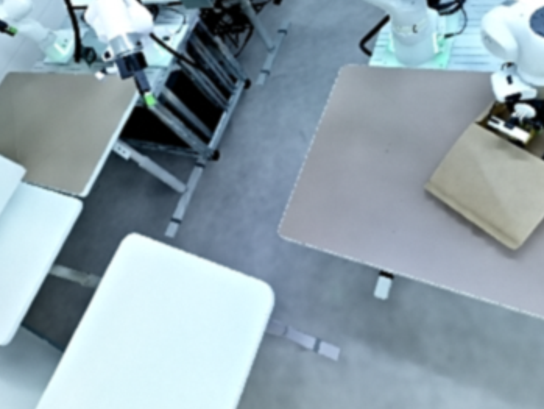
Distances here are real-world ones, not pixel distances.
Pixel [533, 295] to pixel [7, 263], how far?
1.88m or so.
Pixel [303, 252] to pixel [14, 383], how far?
1.30m or so.
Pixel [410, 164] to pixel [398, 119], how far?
0.15m or so.
